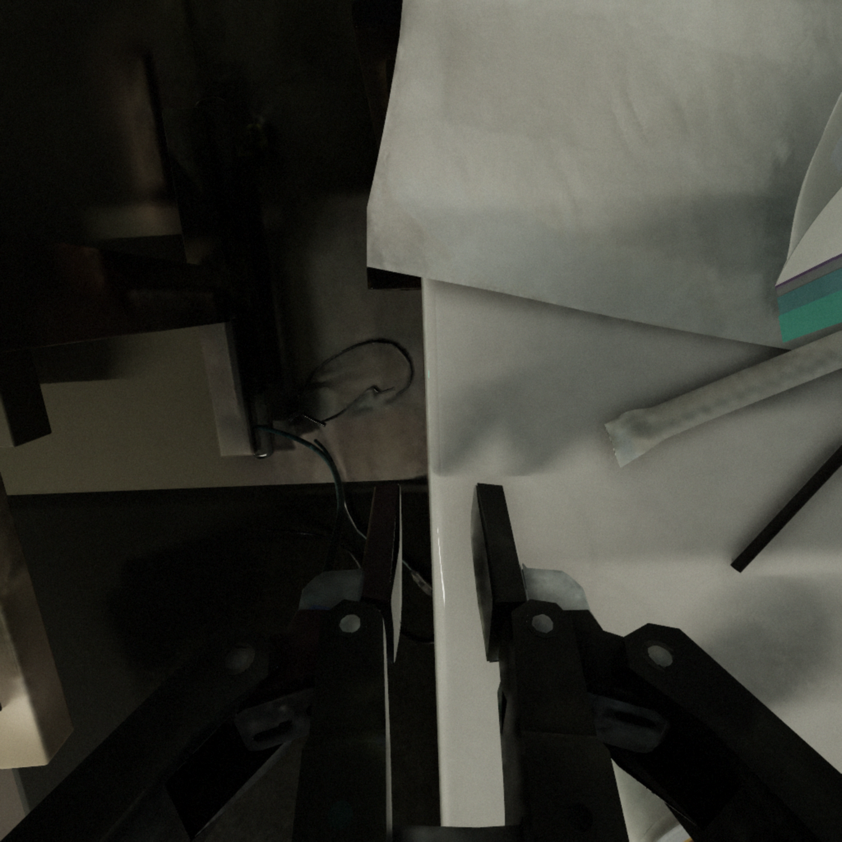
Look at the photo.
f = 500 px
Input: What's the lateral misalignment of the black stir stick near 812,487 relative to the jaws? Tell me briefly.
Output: That's 11.0 cm to the right.
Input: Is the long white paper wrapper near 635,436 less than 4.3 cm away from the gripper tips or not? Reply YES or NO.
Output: NO
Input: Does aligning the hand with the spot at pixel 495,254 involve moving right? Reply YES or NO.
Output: YES
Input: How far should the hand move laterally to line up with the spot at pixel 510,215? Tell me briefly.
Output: Should be 1.8 cm to the right.
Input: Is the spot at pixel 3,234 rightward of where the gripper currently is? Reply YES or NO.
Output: NO
